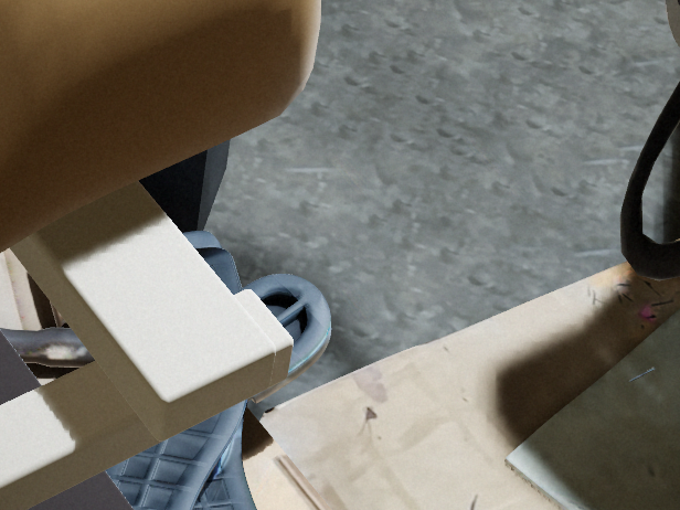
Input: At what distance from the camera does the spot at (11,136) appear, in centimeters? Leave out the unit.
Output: 48.7
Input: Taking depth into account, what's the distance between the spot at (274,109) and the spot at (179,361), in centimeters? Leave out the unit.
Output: 8.7
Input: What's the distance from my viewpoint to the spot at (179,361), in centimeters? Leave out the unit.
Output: 50.1
